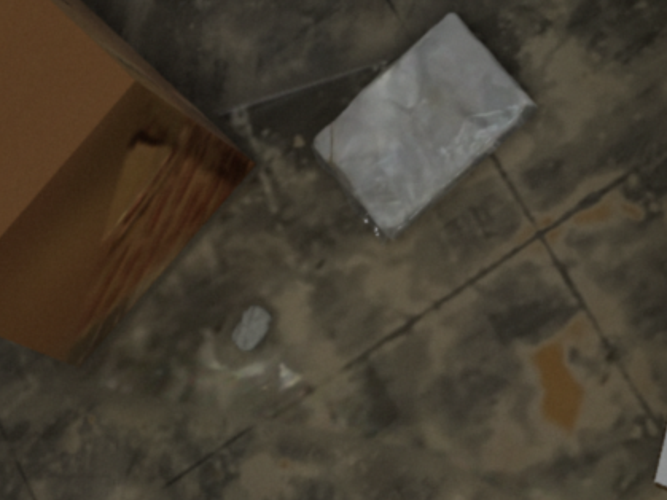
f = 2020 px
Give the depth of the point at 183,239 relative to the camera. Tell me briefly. Approximately 2.24 m.
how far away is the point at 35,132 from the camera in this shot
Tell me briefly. Looks like 2.02 m.
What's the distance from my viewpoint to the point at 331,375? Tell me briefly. Depth: 2.14 m.
